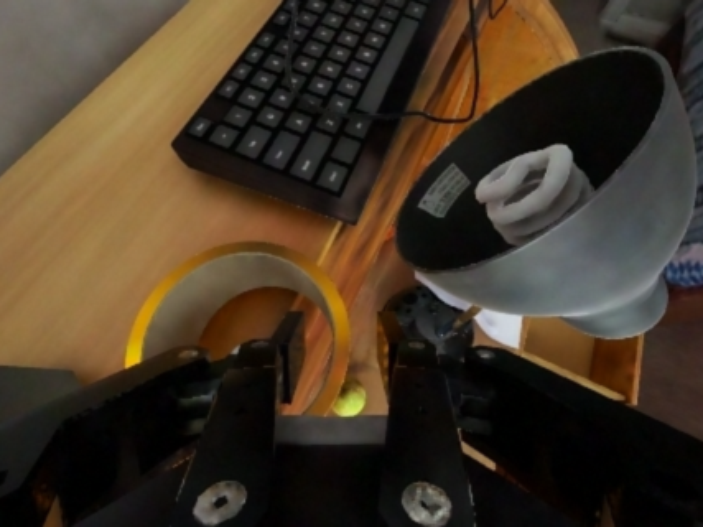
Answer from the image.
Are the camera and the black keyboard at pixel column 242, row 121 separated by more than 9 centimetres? Yes.
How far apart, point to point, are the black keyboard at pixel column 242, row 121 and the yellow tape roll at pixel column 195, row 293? It's about 12.3 centimetres.
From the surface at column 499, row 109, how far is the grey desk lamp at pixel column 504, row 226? About 8.3 centimetres.
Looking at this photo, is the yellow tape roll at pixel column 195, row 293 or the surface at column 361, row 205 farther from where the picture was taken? The surface at column 361, row 205, it's more distant.
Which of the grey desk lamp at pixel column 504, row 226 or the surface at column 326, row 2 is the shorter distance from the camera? The grey desk lamp at pixel column 504, row 226 sits closer.
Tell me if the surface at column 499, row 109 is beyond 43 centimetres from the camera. No.
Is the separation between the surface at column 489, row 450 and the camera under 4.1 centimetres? No.
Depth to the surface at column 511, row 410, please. Roughly 8.9 centimetres.
